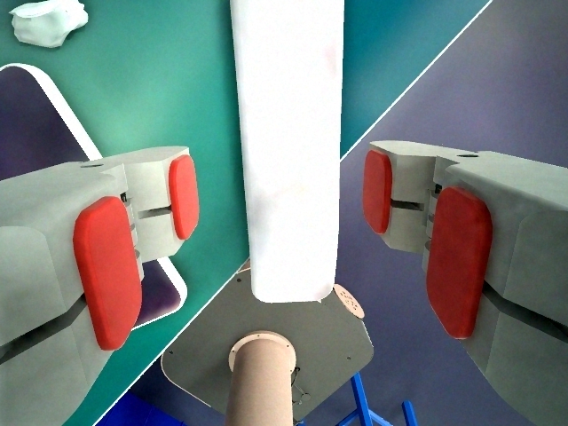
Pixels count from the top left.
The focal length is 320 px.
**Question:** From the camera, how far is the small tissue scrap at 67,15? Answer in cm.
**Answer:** ~16 cm

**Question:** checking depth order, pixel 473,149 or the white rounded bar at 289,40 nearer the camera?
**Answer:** the white rounded bar at 289,40

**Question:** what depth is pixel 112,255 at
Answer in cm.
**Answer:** ~7 cm

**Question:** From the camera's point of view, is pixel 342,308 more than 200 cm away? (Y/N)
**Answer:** N

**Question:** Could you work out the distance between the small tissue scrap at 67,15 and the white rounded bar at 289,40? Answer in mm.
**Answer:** ~111 mm

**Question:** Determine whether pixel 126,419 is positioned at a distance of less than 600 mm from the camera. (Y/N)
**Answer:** N

